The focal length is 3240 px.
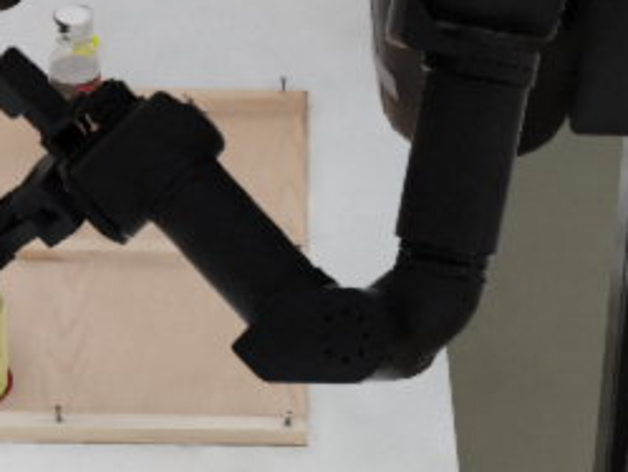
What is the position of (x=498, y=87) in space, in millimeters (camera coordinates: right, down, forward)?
(146, -118, 2572)

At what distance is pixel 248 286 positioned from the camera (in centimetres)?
265.0

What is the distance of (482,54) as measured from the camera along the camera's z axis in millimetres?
2563

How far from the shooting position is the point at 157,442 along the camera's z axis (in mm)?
3004

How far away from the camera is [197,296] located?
3184mm

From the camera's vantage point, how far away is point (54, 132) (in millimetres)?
2814

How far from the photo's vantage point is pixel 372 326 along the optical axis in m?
2.564

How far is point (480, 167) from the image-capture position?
257.5cm

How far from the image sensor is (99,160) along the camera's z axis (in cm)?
270.3

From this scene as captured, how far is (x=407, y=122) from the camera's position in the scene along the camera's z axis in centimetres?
284.8
